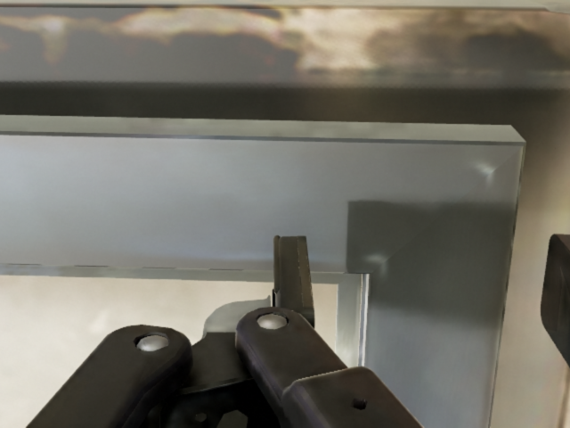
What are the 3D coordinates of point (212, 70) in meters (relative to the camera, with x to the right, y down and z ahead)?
(-0.025, -0.049, 0.259)

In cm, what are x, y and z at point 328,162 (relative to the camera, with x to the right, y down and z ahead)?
(1.1, -1.2, 18.5)

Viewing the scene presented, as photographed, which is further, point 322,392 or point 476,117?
point 476,117

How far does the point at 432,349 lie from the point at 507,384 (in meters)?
0.118

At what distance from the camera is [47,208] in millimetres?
193

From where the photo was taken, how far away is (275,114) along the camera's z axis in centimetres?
26.5

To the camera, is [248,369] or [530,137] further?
[530,137]

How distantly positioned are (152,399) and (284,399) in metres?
0.019

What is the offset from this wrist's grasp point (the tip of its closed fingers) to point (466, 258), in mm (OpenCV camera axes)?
(15, -2, 22)

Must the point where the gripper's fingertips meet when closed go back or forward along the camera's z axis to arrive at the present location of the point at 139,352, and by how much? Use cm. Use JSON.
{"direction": "back", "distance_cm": 5.9}

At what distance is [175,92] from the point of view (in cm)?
26.2

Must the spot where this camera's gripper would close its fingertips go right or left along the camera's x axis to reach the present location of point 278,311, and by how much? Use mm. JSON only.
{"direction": "left", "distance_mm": 32}

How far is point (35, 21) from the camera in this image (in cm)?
25.4

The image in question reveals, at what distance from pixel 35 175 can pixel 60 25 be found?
0.275 feet

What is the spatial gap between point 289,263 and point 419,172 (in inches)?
2.07

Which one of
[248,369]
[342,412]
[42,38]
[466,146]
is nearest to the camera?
[342,412]

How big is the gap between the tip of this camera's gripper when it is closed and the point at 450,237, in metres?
0.024

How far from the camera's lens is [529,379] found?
30.4 centimetres

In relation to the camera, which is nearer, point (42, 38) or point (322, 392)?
point (322, 392)

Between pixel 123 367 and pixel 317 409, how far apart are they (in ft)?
0.101

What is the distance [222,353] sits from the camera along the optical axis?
12.3 cm

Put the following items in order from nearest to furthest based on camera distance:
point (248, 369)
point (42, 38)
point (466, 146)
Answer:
point (248, 369), point (466, 146), point (42, 38)

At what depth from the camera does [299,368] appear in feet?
0.354

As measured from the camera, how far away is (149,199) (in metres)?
0.191

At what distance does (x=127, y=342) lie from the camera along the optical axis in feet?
0.376

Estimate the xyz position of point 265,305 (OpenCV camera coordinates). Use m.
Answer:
(-0.003, 0.016, 0.137)
